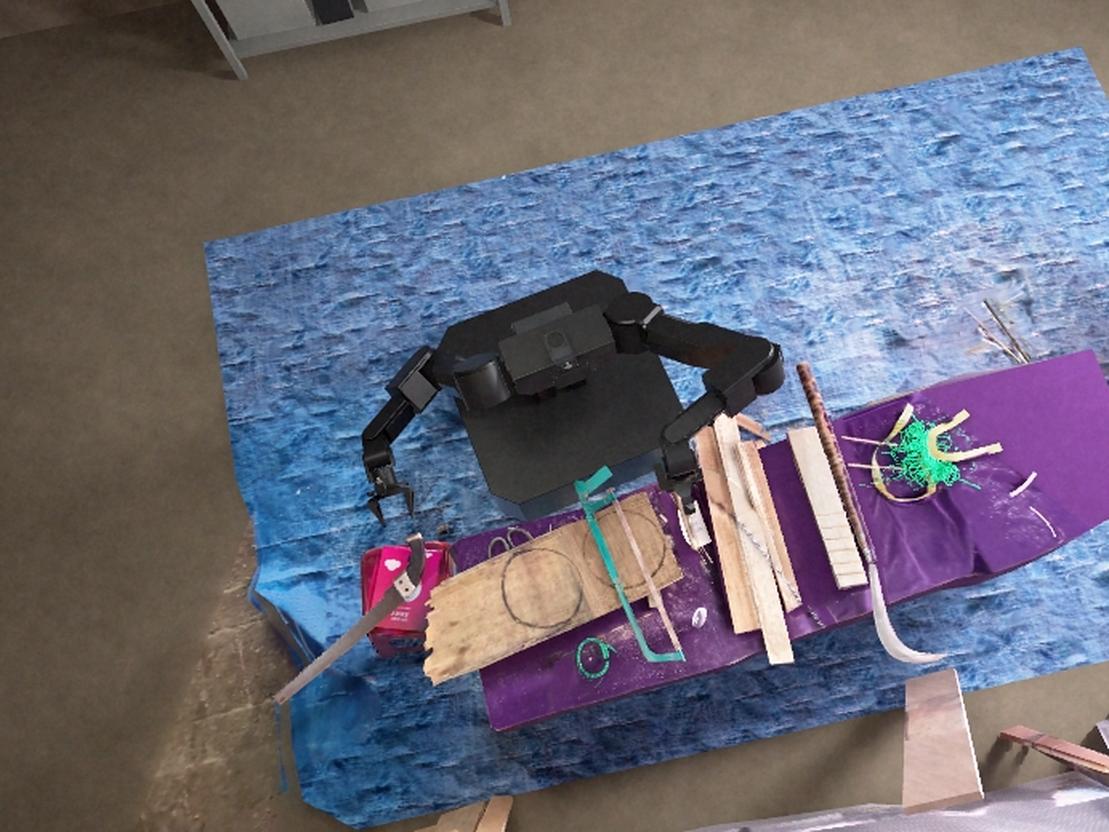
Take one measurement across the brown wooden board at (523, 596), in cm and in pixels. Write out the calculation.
True size ~ 44.3 cm
Opposite edges: (426, 639), (604, 561)
Size in pixels = sqrt((604 - 426)**2 + (639 - 561)**2) = 194 px
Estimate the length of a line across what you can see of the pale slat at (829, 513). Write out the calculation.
True size ~ 39.9 cm
Opposite edges: (800, 429), (854, 586)
Size in pixels = sqrt((854 - 800)**2 + (586 - 429)**2) = 166 px
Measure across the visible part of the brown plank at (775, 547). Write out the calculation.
True size ~ 42.6 cm
Opposite edges: (744, 440), (793, 609)
Size in pixels = sqrt((793 - 744)**2 + (609 - 440)**2) = 176 px
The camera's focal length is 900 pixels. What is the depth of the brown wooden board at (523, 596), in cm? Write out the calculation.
Distance = focal length * true size / size in pixels = 900 * 44.3 / 194 = 205.5 cm
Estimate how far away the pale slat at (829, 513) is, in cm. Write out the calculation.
Distance = focal length * true size / size in pixels = 900 * 39.9 / 166 = 216.3 cm
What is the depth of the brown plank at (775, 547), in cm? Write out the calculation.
Distance = focal length * true size / size in pixels = 900 * 42.6 / 176 = 217.8 cm
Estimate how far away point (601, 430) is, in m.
2.598
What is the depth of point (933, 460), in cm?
219.7
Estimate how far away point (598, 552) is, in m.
2.130
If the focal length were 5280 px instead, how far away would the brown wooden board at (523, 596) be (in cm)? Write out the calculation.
Distance = focal length * true size / size in pixels = 5280 * 44.3 / 194 = 1205.7 cm
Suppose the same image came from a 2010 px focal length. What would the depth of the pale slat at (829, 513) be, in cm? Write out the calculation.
Distance = focal length * true size / size in pixels = 2010 * 39.9 / 166 = 483.1 cm
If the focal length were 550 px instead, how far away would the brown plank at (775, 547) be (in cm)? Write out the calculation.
Distance = focal length * true size / size in pixels = 550 * 42.6 / 176 = 133.1 cm
